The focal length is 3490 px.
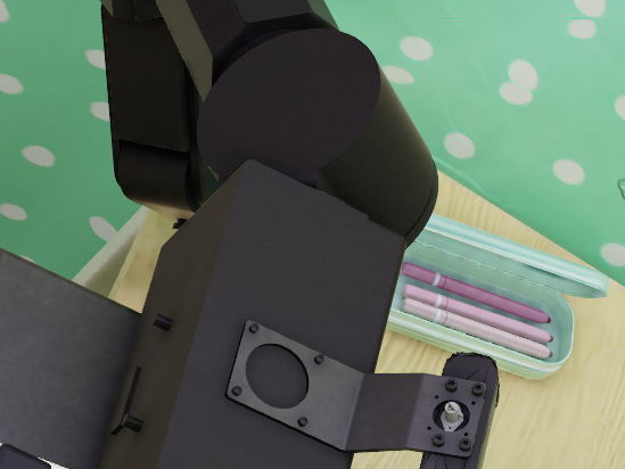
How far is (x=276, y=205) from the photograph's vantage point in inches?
79.65

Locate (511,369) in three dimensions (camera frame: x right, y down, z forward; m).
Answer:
(0.156, 0.105, 2.735)

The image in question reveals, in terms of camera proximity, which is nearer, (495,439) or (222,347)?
(222,347)

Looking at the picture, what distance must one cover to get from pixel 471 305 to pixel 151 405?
31.24 inches

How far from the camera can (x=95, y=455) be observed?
203.3 centimetres

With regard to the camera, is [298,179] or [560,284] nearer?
[298,179]

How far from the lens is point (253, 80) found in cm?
212.4

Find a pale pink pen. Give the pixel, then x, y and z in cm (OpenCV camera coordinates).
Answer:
(511,340), at (15.6, 8.3, 274.0)

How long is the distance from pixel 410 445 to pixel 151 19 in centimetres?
55.9

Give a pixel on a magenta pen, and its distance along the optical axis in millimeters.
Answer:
[413,269], 2726 millimeters

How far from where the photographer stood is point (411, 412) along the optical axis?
77.36 inches

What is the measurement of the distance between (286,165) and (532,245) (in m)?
0.766

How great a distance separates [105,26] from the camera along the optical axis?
8.033 feet

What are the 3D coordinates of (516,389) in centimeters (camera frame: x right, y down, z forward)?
(15.9, 12.2, 273.9)

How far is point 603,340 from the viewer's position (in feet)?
9.188

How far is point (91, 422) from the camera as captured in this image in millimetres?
2041

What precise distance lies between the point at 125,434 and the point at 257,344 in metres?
0.097

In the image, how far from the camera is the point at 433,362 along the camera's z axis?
106.84 inches

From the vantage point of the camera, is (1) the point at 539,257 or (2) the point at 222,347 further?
(1) the point at 539,257
